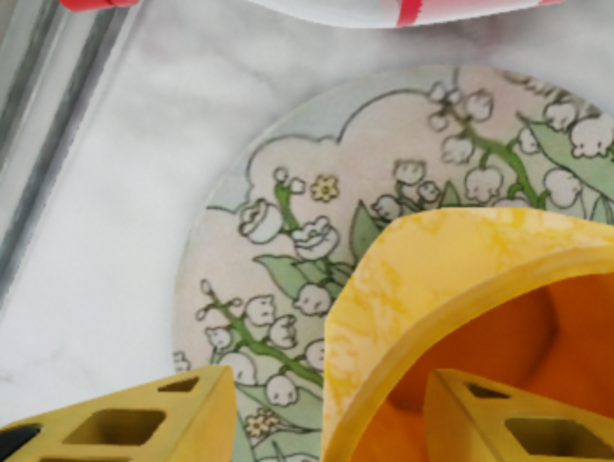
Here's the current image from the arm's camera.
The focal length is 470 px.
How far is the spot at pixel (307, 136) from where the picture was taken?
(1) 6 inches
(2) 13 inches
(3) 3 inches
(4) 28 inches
1
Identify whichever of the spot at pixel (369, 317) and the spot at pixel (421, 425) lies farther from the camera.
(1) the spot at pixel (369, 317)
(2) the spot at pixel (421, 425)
2
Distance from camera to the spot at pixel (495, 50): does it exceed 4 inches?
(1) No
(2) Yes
2
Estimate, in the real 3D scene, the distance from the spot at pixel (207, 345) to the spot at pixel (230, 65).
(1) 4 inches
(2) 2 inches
1
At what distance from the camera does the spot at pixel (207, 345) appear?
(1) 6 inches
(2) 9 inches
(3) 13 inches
1
